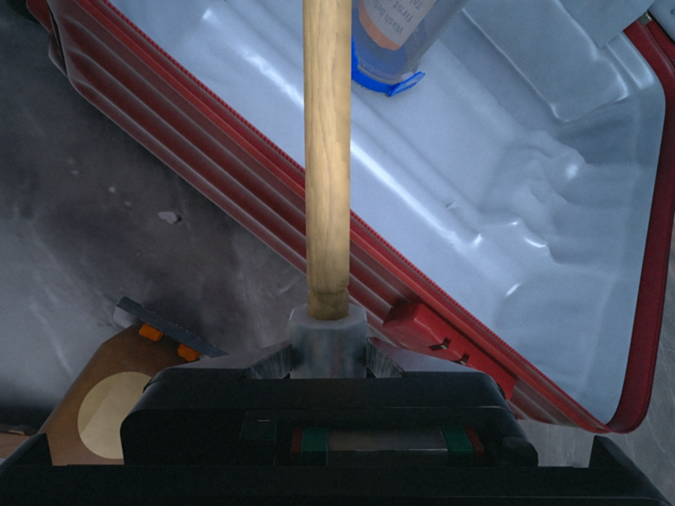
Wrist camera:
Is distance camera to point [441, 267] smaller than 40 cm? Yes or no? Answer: Yes
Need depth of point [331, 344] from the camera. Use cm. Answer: Around 13.6 cm
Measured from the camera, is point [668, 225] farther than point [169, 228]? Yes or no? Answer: Yes
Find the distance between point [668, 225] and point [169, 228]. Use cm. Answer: Around 37.5 cm
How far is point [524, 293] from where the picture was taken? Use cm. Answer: Around 36.3 cm
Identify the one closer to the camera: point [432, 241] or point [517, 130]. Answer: Point [432, 241]
